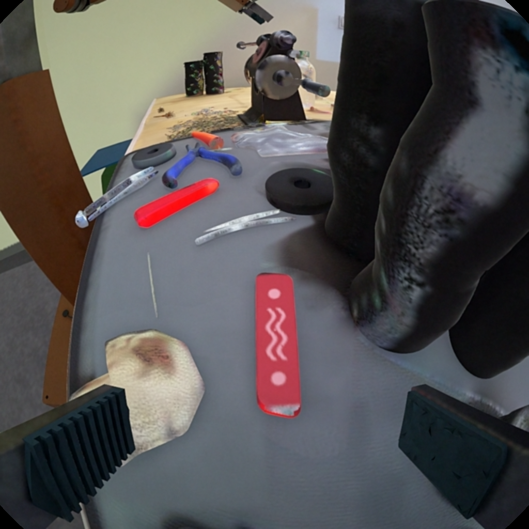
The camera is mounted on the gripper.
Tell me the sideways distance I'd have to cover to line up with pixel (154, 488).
Left 5.2 cm.
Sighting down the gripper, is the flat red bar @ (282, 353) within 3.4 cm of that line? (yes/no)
Yes.
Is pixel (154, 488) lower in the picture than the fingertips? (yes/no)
Yes.
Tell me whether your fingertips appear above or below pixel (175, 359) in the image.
Below.
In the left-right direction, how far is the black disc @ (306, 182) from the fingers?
Right 3.7 cm.
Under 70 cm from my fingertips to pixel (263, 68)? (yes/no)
Yes.
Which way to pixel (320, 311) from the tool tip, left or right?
Right.
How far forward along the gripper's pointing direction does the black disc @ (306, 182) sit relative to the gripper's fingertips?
13.5 cm.
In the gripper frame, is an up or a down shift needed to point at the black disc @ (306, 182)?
Up.
